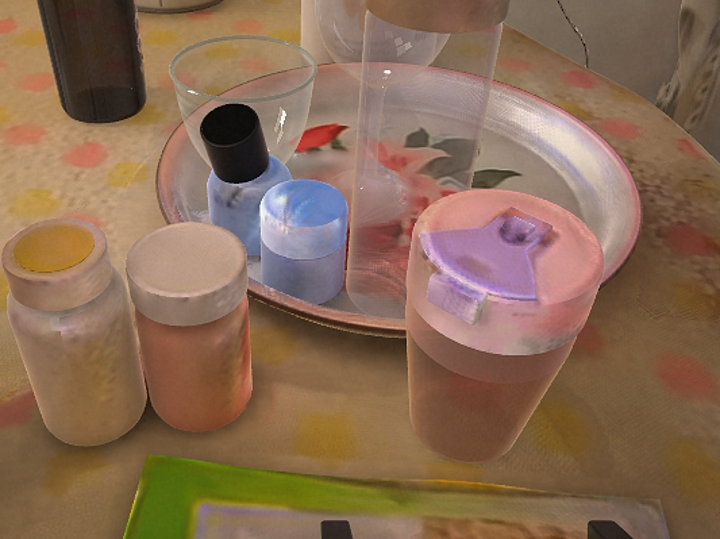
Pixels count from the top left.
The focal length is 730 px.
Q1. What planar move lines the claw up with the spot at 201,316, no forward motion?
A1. 3.3 in left, 1.8 in up.

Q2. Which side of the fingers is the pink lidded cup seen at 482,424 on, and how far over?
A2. 1.4 in right.

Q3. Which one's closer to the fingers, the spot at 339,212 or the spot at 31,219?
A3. The spot at 339,212.

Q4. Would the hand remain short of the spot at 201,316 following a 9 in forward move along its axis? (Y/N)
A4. N.

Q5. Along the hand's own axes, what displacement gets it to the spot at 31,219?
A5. 8.7 in left, 3.5 in up, 12.2 in forward.

